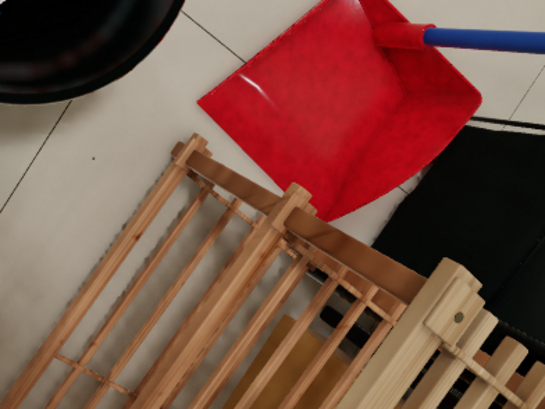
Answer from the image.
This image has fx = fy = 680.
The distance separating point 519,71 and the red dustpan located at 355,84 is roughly 30.6 centimeters.
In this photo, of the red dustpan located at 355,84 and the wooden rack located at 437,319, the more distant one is the red dustpan.
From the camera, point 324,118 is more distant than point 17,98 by 46.7 centimeters.
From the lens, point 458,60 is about 103.4 centimeters away.
